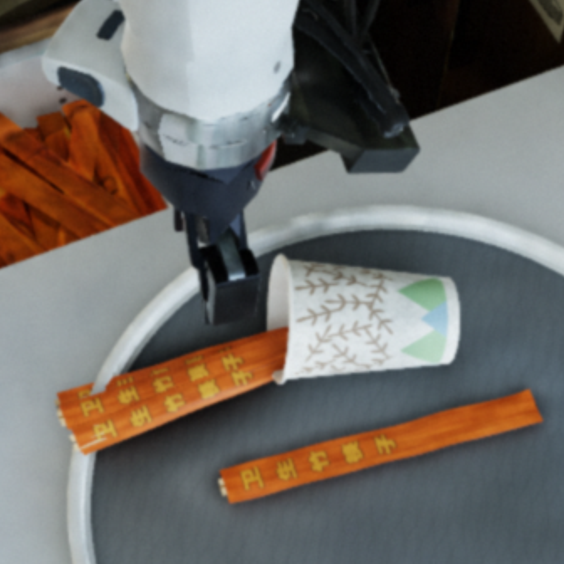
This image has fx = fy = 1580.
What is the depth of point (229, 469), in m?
1.08
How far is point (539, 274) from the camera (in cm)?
115.7
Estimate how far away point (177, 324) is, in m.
1.14
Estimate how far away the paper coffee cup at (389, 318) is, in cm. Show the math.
Physical size ≈ 14.0 cm
Edges: (267, 318), (459, 318)
Size in the image = 459 - 267 = 192 px
Depth = focal length * physical size / size in the image = 1580 * 14.0 / 192 = 115.2 cm
